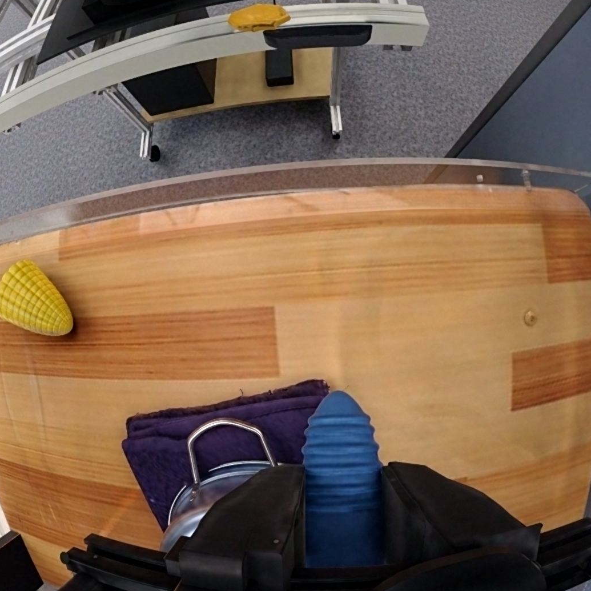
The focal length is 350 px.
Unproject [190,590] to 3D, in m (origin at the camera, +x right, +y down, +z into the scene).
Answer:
(-0.015, 0.040, 0.034)

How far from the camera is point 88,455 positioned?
0.492ft

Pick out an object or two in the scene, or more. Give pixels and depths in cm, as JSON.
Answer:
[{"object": "yellow toy food", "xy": [16, 305], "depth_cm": 12.6}]

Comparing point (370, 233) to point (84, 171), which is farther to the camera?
point (84, 171)

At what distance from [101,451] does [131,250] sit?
0.104 m

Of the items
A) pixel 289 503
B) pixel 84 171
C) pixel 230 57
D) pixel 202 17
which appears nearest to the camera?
pixel 289 503

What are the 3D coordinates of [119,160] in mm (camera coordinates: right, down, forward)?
(-465, -350, 790)

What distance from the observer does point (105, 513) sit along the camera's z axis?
0.148 meters

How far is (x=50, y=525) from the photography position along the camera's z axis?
0.496 ft

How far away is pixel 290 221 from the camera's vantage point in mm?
146

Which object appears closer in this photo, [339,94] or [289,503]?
[289,503]

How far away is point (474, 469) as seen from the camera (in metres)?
0.136

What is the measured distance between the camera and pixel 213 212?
5.85 inches

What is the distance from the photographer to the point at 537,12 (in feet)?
2.366

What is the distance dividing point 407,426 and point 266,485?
9.2 cm

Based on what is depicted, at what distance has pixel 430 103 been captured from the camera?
0.739m

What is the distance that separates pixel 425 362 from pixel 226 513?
0.367ft

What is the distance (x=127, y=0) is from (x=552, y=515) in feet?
1.274
